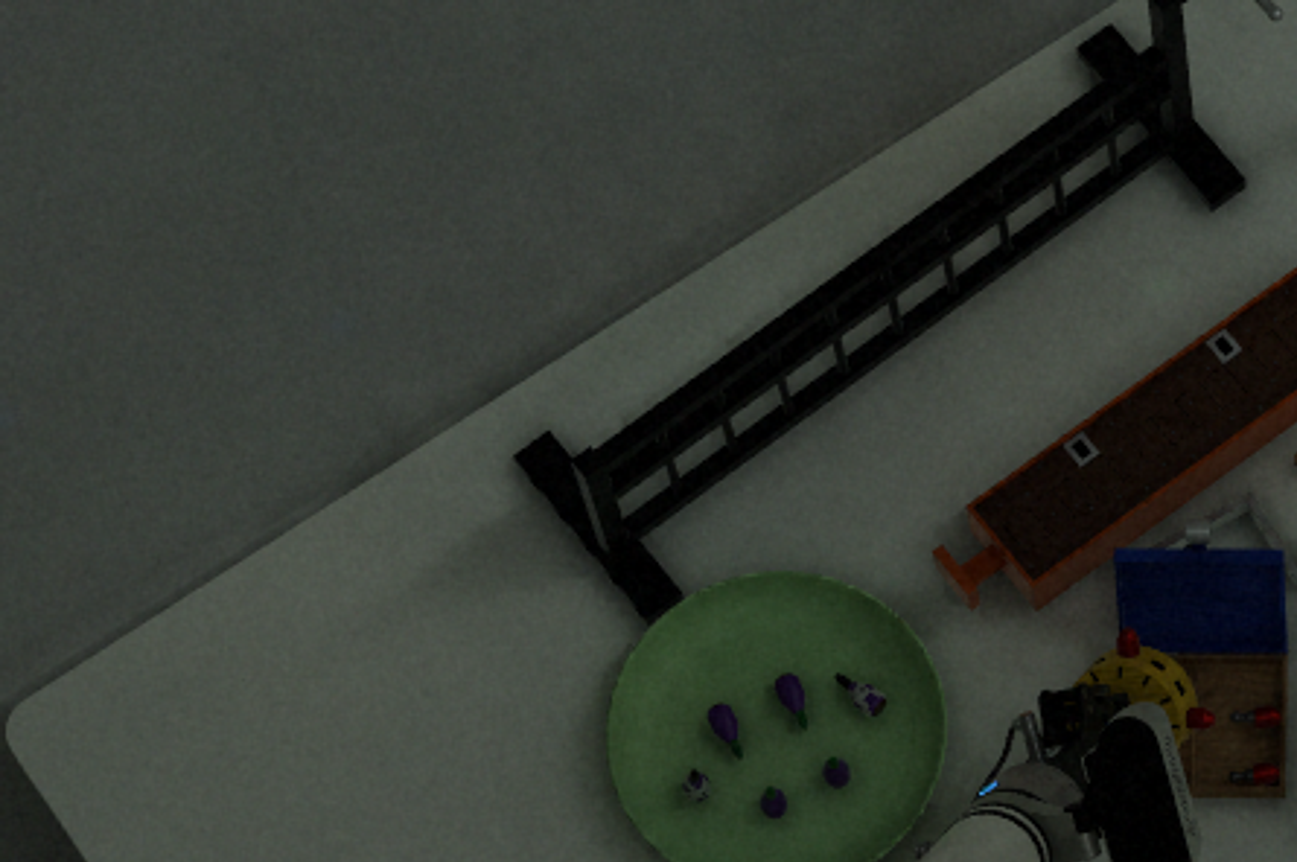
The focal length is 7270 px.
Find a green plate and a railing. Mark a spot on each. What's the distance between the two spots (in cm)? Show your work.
Green plate: at (703, 647), depth ≈ 419.9 cm
Railing: at (1176, 132), depth ≈ 426.5 cm
Difference in the image plane ≈ 40.7 cm
Depth difference = 426.5 - 419.9 = 6.6 cm
Distance = √(difference in the image plane² + depth difference²) = √(40.7² + 6.6²) = 41.2 cm
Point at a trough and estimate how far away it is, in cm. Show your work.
Pixel: (1237, 417)
Edges: (1141, 378), (1215, 480)
Apparent span = √((1215 - 1141)² + (480 - 378)²) = 126 px
True span ≈ 7.3 cm
Distance = focal length · true span / apparent span = 7270 · 7.3 / 126 = 421.2 cm
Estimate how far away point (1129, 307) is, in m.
4.27
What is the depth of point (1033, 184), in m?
4.19
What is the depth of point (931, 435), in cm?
424.6
